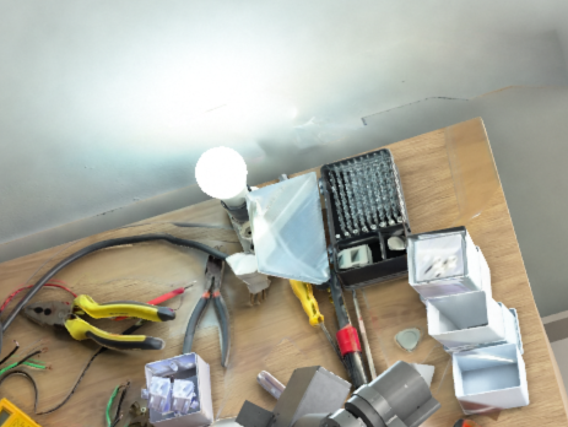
The estimated depth of the white box at 431,268 from the camera is 2.02 metres.
The distance from the camera to the yellow multimeter at 5,426 comes out to 2.15 metres.
In camera coordinates, the spot at pixel 373,187 has a depth of 2.16 metres.
The range from the camera to the spot at pixel 482,363 is 2.02 metres.
The white box at 431,268 and the yellow multimeter at 5,426 are 0.56 metres apart.
The distance from the camera to the whitish plastic blocks at 182,389 comes out to 2.07 metres.
